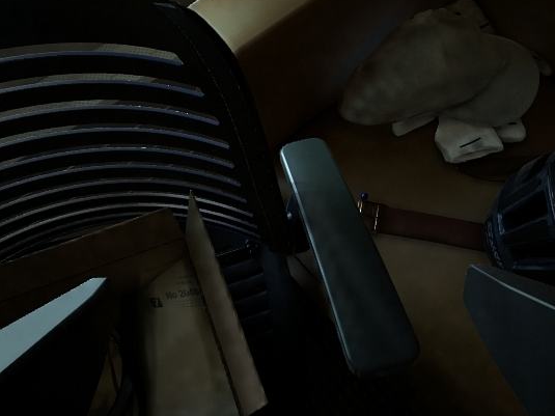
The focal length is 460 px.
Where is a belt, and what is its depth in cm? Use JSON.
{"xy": [428, 225], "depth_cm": 64.4}
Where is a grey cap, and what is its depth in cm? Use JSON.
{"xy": [389, 82], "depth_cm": 63.7}
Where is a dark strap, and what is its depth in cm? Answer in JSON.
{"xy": [133, 373], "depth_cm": 58.4}
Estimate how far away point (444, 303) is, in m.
0.611
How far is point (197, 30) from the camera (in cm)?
31.4
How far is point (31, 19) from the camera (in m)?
0.335
